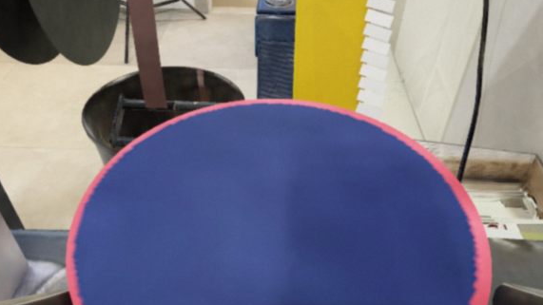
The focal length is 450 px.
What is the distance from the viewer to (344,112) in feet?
0.461

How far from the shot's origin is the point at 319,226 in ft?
0.344

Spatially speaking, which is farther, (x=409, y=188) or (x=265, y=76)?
(x=265, y=76)

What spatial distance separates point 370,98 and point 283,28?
0.096 m

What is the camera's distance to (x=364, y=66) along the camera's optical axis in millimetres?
381

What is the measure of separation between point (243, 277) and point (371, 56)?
1.038 feet

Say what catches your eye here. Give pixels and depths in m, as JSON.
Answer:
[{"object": "brown ribbon", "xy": [154, 75], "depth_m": 0.717}]

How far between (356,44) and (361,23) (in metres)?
0.017

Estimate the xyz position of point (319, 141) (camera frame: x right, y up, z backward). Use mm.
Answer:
(14, 3, -129)

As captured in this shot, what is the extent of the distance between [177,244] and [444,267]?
0.059 meters

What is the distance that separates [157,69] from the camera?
0.710m

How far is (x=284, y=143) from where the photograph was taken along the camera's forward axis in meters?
0.128

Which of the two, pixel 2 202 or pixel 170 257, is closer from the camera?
pixel 170 257

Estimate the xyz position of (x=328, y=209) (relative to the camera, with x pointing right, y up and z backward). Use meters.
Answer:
(0.014, -0.014, -0.109)

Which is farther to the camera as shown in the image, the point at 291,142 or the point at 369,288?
the point at 291,142

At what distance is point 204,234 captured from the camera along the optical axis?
4.04 inches

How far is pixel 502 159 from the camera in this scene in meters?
0.934

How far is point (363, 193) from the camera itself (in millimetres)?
114
